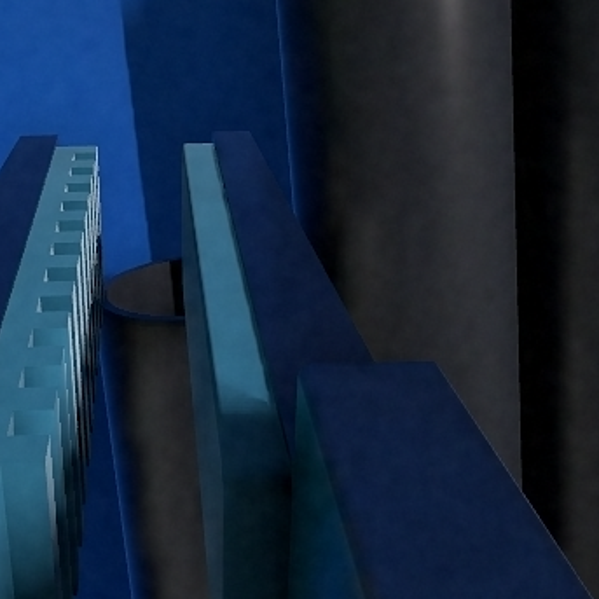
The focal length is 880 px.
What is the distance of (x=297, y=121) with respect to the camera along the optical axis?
0.316ft

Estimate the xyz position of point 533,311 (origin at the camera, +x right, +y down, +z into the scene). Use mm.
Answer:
(26, 1, 107)

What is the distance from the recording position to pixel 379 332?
0.322 feet

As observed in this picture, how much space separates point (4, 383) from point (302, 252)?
23 mm

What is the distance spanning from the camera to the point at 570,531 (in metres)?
0.113

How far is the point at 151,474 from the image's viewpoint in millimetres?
100

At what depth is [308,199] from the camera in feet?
0.323

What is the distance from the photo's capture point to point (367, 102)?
3.53 inches

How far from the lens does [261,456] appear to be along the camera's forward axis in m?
0.041

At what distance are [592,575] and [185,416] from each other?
53mm

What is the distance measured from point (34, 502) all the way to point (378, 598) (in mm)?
20

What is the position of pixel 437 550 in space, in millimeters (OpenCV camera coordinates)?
(4, 7, 28)

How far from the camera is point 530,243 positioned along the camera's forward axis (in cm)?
10.5

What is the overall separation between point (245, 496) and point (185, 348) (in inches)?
2.16

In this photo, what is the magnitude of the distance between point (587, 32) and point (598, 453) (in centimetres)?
4.7

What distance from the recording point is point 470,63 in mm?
90

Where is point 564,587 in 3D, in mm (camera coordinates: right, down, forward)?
(7, 8, 27)
